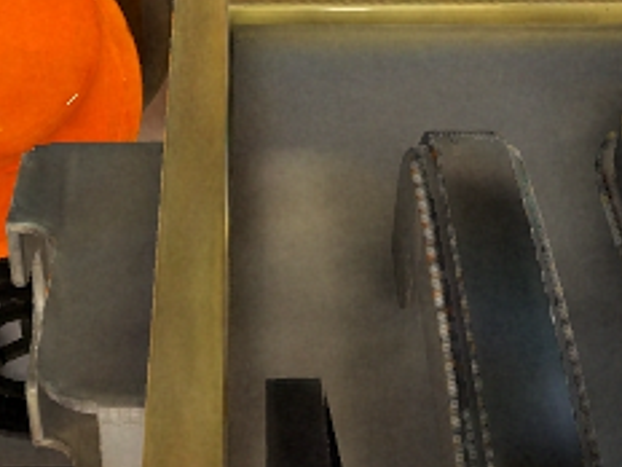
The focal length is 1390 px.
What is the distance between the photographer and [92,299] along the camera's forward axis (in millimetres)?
252

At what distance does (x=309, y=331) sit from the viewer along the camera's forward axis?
0.233 m

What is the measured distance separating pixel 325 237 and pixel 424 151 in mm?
36

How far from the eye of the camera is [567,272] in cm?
24.6

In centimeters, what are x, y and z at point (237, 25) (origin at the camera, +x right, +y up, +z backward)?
(-1.6, 4.6, -30.3)

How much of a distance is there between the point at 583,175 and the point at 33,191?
0.107m

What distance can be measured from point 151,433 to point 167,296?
3.0 centimetres

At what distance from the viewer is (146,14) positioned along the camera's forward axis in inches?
19.61

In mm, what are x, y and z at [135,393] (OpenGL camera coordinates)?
(-30, -27, -234)

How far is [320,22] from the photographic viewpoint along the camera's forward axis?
0.304 meters

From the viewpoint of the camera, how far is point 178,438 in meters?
0.207

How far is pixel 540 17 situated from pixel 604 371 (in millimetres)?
104

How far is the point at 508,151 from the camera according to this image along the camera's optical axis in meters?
0.217

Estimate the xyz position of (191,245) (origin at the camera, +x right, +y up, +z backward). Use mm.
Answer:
(-21, -2, -240)

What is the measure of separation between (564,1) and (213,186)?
99 millimetres

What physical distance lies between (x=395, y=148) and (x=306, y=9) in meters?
0.047

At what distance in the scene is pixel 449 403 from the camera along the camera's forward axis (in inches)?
7.20

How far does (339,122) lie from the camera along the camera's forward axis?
0.278m
